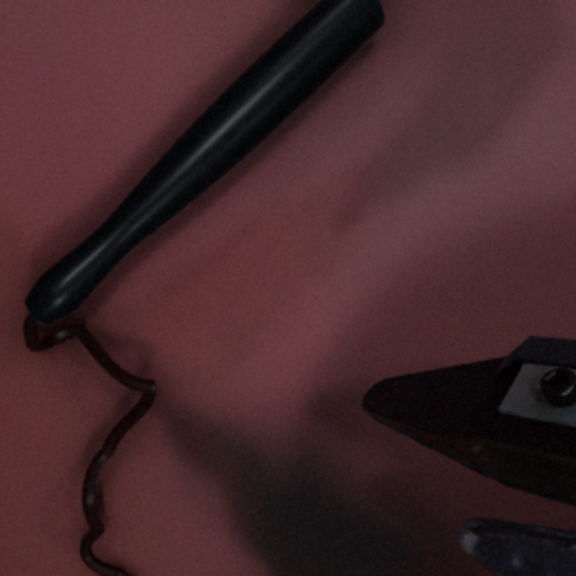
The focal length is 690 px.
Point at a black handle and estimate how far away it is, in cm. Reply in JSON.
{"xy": [251, 95], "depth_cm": 20.7}
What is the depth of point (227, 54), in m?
0.224
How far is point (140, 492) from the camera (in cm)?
25.4
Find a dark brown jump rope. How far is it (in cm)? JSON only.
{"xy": [130, 380], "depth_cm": 22.5}
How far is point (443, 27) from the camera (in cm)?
23.1
